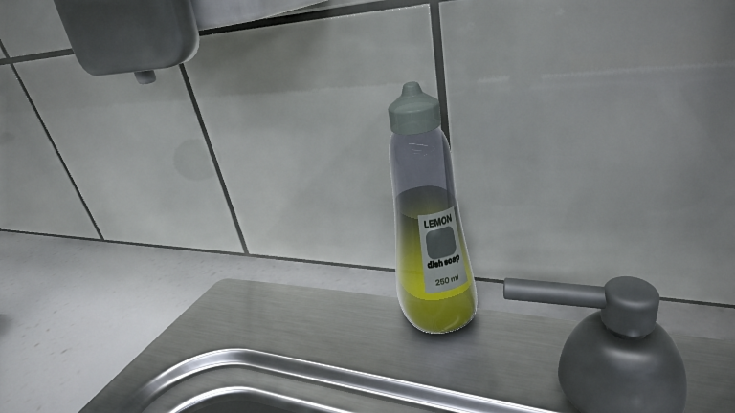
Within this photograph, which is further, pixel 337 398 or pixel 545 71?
pixel 337 398

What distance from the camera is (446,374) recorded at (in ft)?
0.88

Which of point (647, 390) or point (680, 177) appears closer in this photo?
point (647, 390)

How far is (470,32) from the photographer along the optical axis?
25.9 cm

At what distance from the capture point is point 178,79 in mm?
355

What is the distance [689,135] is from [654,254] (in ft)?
0.26

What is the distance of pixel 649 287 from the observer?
21.1 cm

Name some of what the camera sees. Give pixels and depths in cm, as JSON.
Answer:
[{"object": "faucet handle", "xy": [621, 303], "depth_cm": 20.8}, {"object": "yellow dish soap bottle", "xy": [430, 273], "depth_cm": 27.3}]

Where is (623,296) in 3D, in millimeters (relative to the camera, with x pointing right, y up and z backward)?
(119, -42, -209)

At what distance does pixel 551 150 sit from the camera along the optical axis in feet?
0.90

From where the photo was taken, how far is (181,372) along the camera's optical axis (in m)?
0.31

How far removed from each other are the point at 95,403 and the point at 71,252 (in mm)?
272

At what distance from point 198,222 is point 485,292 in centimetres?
27.4

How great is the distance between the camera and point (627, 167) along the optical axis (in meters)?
0.26

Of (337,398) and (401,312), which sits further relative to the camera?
(401,312)

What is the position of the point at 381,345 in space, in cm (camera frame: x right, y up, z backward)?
(0.9, -9.2, -29.6)

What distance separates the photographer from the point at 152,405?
0.29m

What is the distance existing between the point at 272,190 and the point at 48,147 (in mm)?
267
